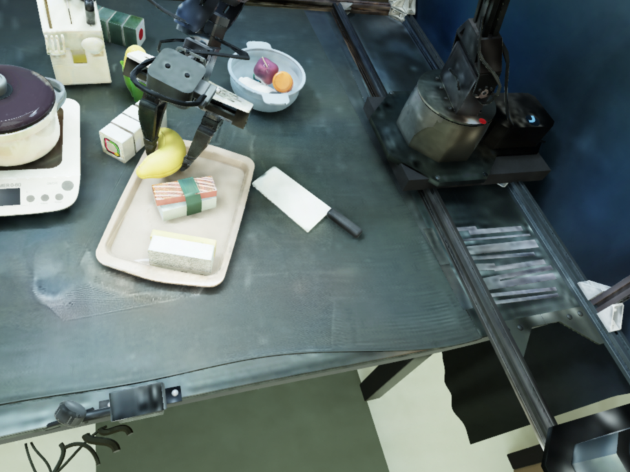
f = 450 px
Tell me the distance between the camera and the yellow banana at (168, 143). The distance between the camera and the yellow banana at (168, 143) comes out to 57.4 cm.
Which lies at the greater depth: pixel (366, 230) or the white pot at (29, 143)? Of the pair pixel (366, 230) and the white pot at (29, 143), the one farther out is pixel (366, 230).
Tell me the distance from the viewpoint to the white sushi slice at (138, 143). The estimated depth of the white sushi slice at (138, 143) from the camera is 61.5 cm.
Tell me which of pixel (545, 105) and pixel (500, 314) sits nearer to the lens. Of pixel (500, 314) and pixel (545, 105), the one nearer the lens is pixel (500, 314).
